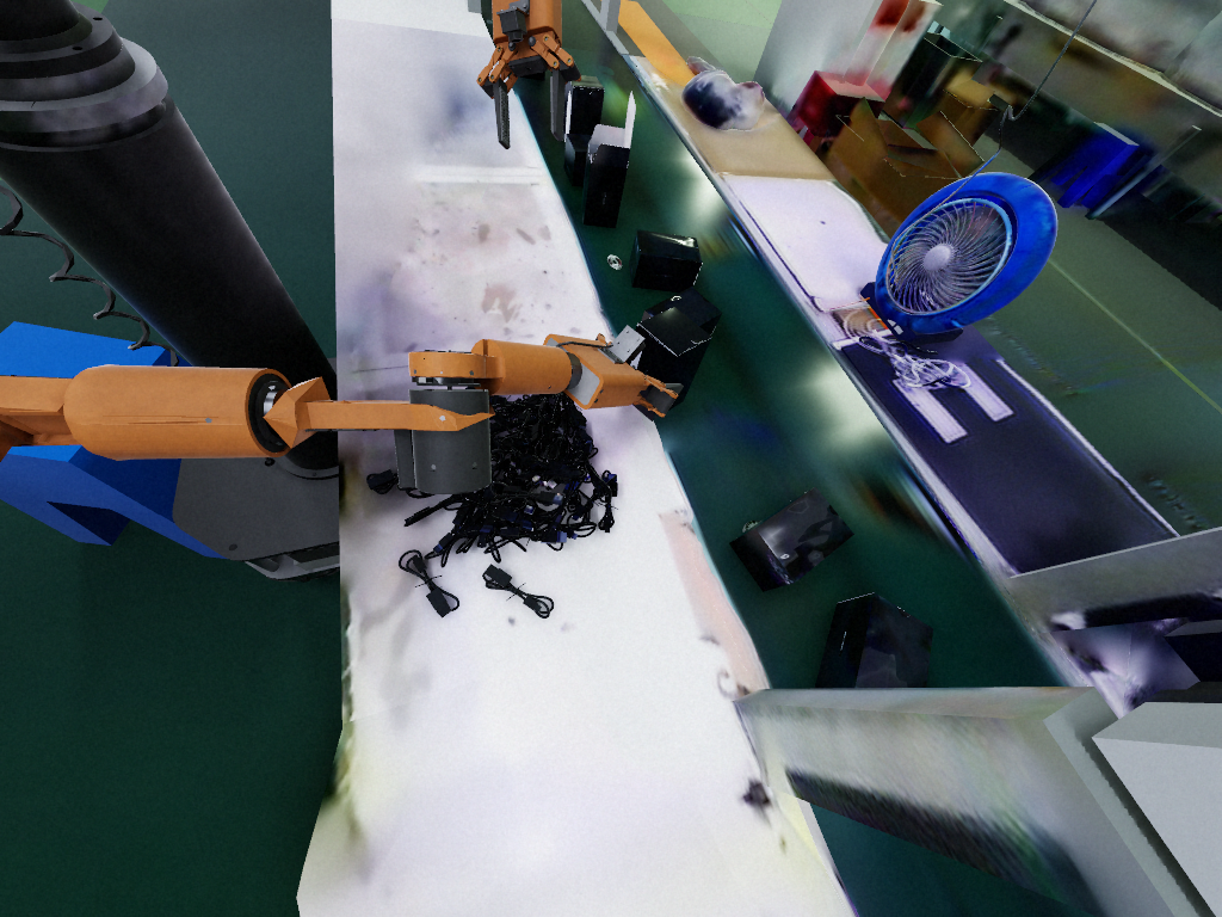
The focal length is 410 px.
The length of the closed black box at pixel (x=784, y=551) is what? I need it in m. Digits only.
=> 0.132
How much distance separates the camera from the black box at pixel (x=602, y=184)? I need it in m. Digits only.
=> 0.769
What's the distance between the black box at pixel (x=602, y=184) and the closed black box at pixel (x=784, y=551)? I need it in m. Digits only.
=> 0.726
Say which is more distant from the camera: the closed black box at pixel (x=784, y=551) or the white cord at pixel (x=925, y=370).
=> white cord
